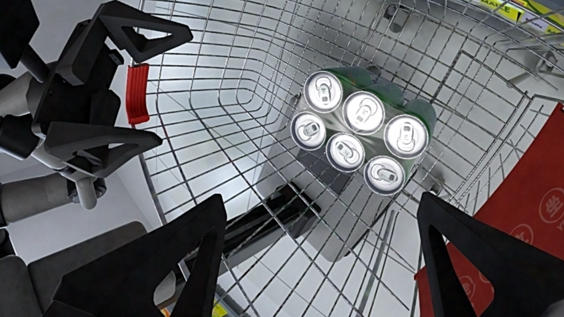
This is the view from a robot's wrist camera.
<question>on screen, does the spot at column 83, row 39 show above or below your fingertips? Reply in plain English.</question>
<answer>The spot at column 83, row 39 appears above the fingertips in the picture.</answer>
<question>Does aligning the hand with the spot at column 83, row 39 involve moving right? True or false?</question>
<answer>false</answer>
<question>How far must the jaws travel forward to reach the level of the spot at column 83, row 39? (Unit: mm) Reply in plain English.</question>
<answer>82 mm or so.</answer>
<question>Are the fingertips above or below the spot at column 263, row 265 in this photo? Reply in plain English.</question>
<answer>The fingertips appear above the spot at column 263, row 265 in the photo.</answer>
